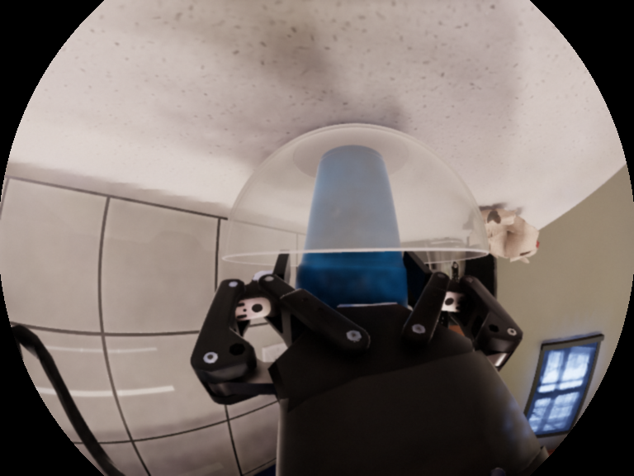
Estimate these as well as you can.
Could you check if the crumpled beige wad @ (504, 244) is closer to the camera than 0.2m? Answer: No
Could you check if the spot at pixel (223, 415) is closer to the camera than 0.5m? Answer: Yes
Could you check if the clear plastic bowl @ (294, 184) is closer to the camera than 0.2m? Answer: Yes
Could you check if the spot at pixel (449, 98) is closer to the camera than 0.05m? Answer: No
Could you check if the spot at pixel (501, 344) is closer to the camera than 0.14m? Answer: Yes
